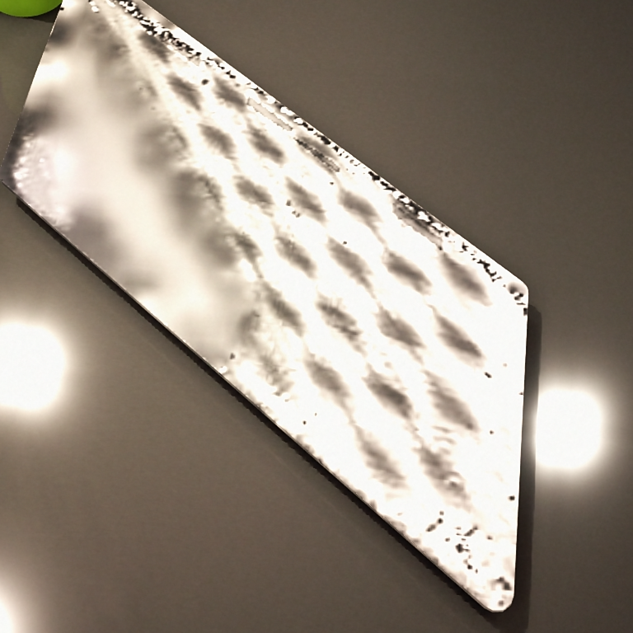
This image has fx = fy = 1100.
Which one is more distant from the lens: the spot at x=65, y=23 or the flat patterned slab at x=367, y=307? Reply in plain English.
Of the spot at x=65, y=23 and the flat patterned slab at x=367, y=307, the camera is farther from the spot at x=65, y=23.
How far off is the spot at x=237, y=241 from whoever took this picture? In inches, please. Reply in plain English.
The depth of the spot at x=237, y=241 is 28.8 inches.
Hey, which is nearer the camera, the spot at x=504, y=599 or the spot at x=369, y=215? Reply in plain English.
Between the spot at x=504, y=599 and the spot at x=369, y=215, the lens is nearest to the spot at x=504, y=599.
Which is the far one, the spot at x=456, y=496 or the spot at x=325, y=211? Reply in plain English.
Of the spot at x=456, y=496 and the spot at x=325, y=211, the one with the larger depth is the spot at x=325, y=211.
How much distance separates the camera from the spot at x=433, y=405? In inches, please. Reply in plain English.
The range from the camera to the spot at x=433, y=405 is 26.5 inches.
Could you work out the distance between the spot at x=325, y=211 and the flat patterned slab at x=367, y=307? In inches, please. Reply in plain English.
From the spot at x=325, y=211 to the flat patterned slab at x=367, y=307 it is 3.2 inches.
